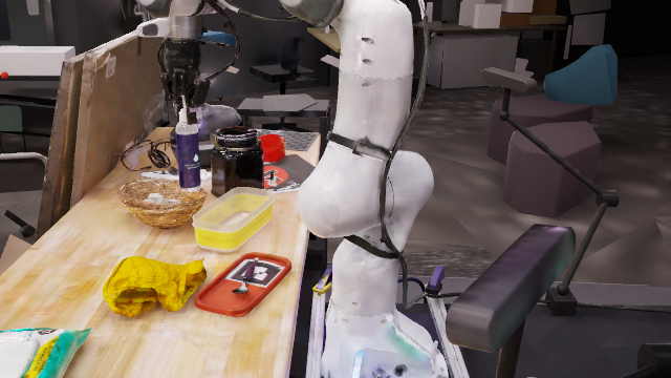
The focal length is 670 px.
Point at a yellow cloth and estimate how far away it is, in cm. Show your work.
Location: (171, 280)
Endpoints: (102, 287), (198, 287)
Apparent size = 198 - 102 = 96 px
Actual size: about 18.1 cm
Depth = focal length * actual size / apparent size = 670 * 18.1 / 96 = 126.3 cm
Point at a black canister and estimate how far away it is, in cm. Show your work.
Location: (239, 170)
Endpoints: (210, 162), (263, 162)
Apparent size = 263 - 210 = 53 px
Actual size: about 14.0 cm
Depth = focal length * actual size / apparent size = 670 * 14.0 / 53 = 177.0 cm
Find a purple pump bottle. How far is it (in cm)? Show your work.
Location: (186, 179)
Endpoints: (185, 100), (190, 192)
Apparent size = sqrt((190 - 185)^2 + (192 - 100)^2) = 92 px
Actual size: about 19.9 cm
Depth = focal length * actual size / apparent size = 670 * 19.9 / 92 = 144.9 cm
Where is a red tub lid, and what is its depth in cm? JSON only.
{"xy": [269, 272], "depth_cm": 137.3}
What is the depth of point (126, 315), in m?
1.193
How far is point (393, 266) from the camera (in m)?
1.076
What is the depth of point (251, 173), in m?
1.742
